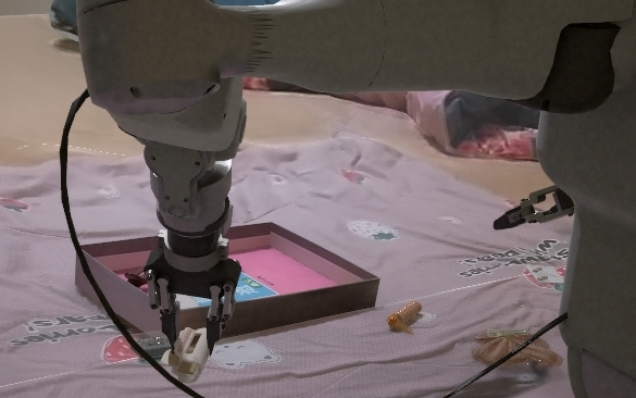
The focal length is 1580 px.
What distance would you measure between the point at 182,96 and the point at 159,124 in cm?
18.0

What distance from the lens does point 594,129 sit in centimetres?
129.5

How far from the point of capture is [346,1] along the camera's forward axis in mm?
1089

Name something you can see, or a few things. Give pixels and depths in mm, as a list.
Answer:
- orange ribbed hair clip (414, 309): 1983 mm

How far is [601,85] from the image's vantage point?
1.21 metres

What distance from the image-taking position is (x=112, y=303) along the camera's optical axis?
1.94 m

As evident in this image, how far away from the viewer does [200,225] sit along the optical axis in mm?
1461

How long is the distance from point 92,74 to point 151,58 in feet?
0.15

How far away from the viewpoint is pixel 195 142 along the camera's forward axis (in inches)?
49.97

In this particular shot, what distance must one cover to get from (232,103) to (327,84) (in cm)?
15.2

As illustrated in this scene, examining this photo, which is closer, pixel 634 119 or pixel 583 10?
pixel 583 10

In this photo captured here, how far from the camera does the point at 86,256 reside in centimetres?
197.3

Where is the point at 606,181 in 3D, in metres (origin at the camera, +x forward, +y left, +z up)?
(1.292, -0.235, 0.015)

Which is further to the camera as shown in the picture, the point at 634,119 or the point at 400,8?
the point at 634,119

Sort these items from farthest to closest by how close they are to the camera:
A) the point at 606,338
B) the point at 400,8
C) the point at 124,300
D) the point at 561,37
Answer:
the point at 124,300 → the point at 606,338 → the point at 561,37 → the point at 400,8

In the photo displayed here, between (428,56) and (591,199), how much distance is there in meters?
0.27

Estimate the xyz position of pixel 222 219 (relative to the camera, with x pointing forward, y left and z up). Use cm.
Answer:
(147.5, 8.9, -1.9)

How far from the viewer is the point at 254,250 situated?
7.114 ft
